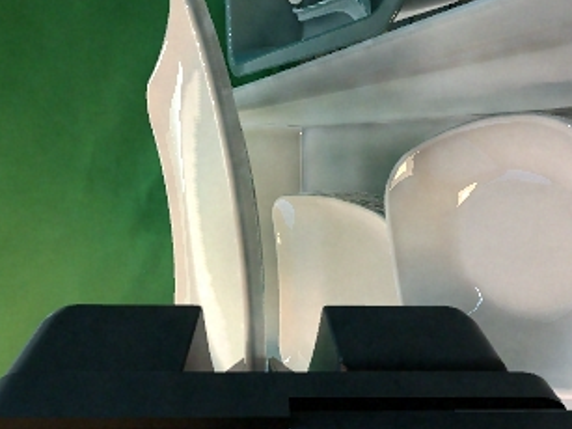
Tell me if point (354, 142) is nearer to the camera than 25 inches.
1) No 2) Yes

2

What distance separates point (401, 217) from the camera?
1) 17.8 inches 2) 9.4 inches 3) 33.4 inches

2

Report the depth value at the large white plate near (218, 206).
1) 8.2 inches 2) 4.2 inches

1

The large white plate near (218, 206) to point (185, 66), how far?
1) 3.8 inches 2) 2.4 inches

1

